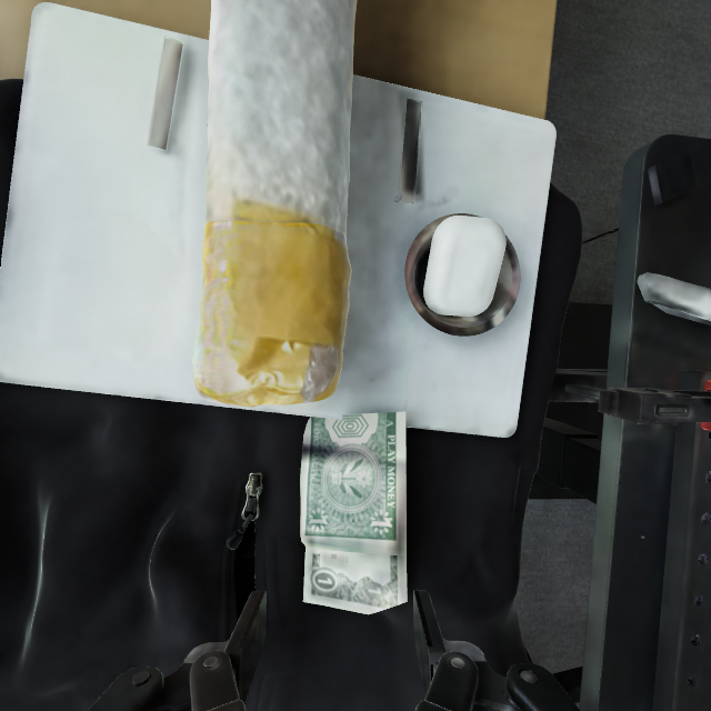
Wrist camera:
In the real scene, the spot at pixel x=57, y=616 and the dollar bills at pixel x=346, y=557 are separated by 15.4 centimetres, point to point.
The depth of the dollar bills at pixel x=346, y=557 is 23.7 centimetres.
Looking at the spot at pixel x=558, y=407 and the spot at pixel x=57, y=616, what sits nearer the lens is the spot at pixel x=57, y=616.
